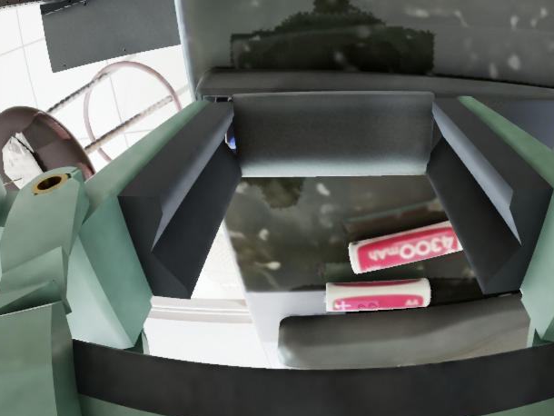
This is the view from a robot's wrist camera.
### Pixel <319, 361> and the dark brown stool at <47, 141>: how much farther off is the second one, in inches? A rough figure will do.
19 inches

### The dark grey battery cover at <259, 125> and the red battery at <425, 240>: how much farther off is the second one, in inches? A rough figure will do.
2 inches

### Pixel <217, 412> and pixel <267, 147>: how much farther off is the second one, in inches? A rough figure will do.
3 inches

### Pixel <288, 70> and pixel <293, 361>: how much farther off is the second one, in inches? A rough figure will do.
2 inches

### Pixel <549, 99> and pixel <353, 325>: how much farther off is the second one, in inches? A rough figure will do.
3 inches

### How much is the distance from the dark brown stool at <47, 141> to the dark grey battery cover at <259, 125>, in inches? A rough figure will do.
29 inches

